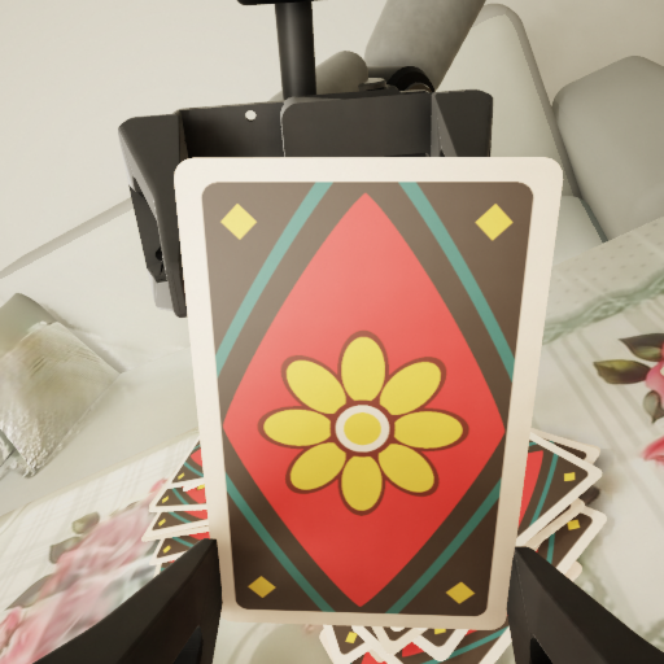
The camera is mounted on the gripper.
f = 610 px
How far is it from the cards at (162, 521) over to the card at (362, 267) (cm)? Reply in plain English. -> As the crow flies, the cards at (162, 521) to the card at (362, 267) is 29 cm.
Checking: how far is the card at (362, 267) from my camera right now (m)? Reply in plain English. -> The z-distance from the camera to the card at (362, 267) is 0.09 m.
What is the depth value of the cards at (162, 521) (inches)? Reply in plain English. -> The range from the camera to the cards at (162, 521) is 13 in.
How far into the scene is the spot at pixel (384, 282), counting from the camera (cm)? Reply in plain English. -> The spot at pixel (384, 282) has a depth from the camera of 9 cm.
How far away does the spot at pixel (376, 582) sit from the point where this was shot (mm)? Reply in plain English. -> From where the picture was taken, the spot at pixel (376, 582) is about 111 mm away.
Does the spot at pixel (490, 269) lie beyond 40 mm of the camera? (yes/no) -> yes
